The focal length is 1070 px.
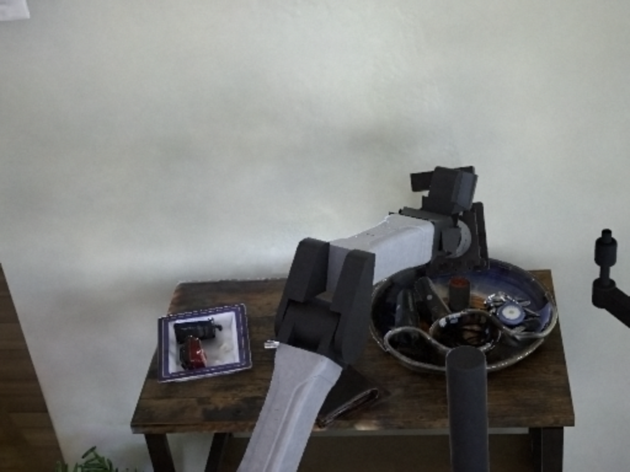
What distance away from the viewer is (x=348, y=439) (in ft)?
6.372

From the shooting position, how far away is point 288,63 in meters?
1.595

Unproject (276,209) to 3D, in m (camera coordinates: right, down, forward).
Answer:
(-0.063, -0.043, 1.738)

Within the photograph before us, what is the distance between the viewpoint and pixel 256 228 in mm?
1761

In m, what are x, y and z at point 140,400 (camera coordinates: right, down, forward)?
(-0.258, 0.244, 1.584)

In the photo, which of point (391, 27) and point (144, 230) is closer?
point (391, 27)

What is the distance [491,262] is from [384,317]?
20.2 centimetres

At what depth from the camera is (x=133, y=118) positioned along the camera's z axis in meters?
1.673

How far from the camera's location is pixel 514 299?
1607 millimetres

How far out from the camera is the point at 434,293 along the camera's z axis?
5.396 ft

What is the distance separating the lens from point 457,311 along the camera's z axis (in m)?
1.599

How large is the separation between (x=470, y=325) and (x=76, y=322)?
730 mm

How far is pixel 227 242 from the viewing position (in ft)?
5.851

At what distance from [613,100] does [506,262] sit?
11.94 inches

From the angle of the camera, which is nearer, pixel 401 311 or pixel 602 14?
pixel 602 14

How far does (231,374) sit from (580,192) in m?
0.609

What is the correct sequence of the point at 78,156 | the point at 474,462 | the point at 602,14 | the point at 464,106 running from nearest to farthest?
the point at 474,462
the point at 602,14
the point at 464,106
the point at 78,156
